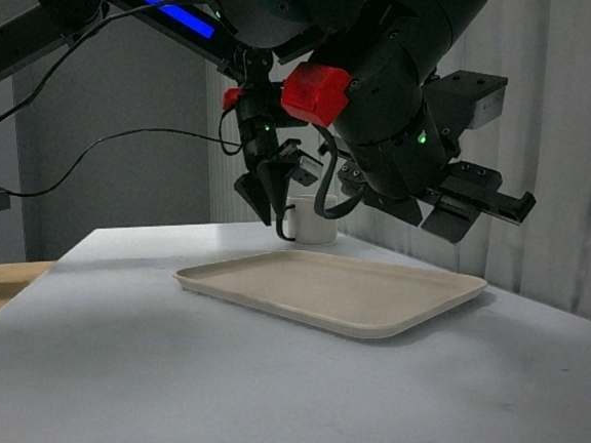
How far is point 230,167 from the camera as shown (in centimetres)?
259.9

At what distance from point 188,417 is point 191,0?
28.8 cm

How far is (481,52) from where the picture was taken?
0.547 m

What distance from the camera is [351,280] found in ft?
1.839

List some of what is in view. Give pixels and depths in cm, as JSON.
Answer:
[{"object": "beige plate", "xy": [378, 293], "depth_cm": 50.0}]

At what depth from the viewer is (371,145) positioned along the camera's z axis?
0.292 meters

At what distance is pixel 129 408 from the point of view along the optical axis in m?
0.266

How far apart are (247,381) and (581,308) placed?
31.2 cm

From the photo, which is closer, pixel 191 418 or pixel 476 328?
pixel 191 418

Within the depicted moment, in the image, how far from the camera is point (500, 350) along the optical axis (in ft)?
1.160

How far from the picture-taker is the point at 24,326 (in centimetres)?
40.8

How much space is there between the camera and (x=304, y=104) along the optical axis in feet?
0.837

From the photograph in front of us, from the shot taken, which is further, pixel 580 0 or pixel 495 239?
pixel 495 239

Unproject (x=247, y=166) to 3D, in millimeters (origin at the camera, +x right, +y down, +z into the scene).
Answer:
(-72, -82, 700)

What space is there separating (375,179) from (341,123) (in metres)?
0.059

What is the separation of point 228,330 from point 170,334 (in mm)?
48

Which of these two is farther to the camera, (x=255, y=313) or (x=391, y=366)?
(x=255, y=313)

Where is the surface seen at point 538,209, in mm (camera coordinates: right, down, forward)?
(237, -12, 475)
